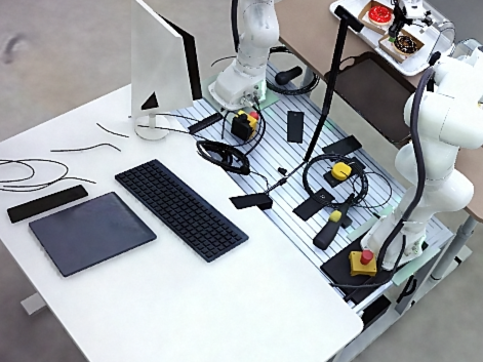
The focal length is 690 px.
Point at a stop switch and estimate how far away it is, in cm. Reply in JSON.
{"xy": [240, 125], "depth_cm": 241.0}
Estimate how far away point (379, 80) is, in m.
2.576
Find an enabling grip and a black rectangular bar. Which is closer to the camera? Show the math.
Enabling grip: pixel (341, 216), depth: about 231.6 cm
Black rectangular bar: pixel (14, 216), depth: about 205.6 cm
Depths: 205.6 < 231.6
Closer: black rectangular bar
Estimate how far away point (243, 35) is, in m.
2.385
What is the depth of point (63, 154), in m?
2.227
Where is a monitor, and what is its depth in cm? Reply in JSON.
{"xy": [176, 83], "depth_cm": 215.8}
